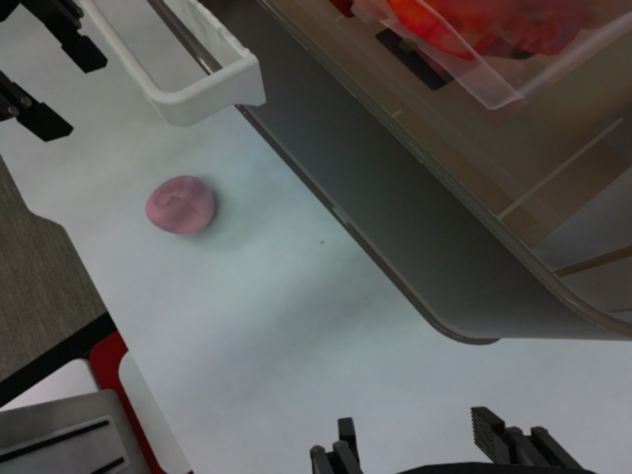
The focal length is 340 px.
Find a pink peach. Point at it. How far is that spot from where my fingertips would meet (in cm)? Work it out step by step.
Where the fingertips would meet: pixel (414, 433), depth ≈ 17.1 cm
Pink peach: pixel (181, 194), depth ≈ 33.0 cm
Forward = object depth - fingertip depth = 33.0 - 17.1 = 15.9 cm
Right of the fingertips ≈ -18.1 cm
Down from the fingertips ≈ -14.1 cm
Total distance = sqrt(forward^2 + right^2 + down^2) = sqrt(15.9^2 + (-18.1)^2 + (-14.1)^2) = 27.9 cm
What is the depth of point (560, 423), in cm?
29.5
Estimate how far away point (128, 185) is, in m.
0.394
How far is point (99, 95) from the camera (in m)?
0.437
